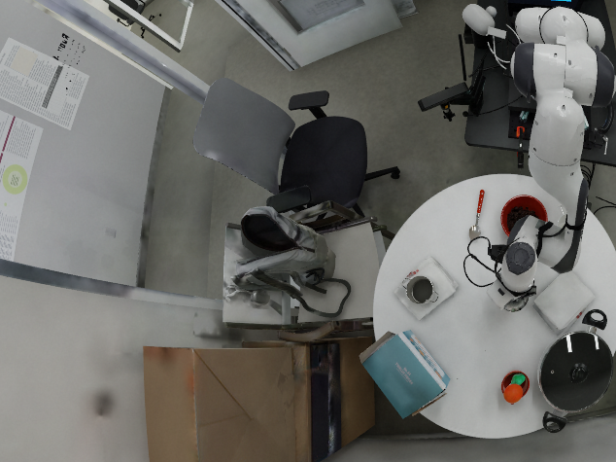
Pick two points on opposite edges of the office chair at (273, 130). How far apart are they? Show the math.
Real size: about 89.1 cm
Opposite edges: (212, 83), (359, 196)
Apparent size = sqrt((359 - 212)^2 + (196 - 83)^2) = 185 px
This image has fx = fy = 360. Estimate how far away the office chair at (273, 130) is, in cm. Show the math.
Depth = focal length * real size / apparent size = 360 * 89.1 / 185 = 173.4 cm
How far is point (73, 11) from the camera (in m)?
1.132
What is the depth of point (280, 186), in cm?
195.9
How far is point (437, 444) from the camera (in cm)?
146.0
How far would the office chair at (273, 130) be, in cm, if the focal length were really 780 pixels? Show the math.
Depth = focal length * real size / apparent size = 780 * 89.1 / 185 = 375.7 cm
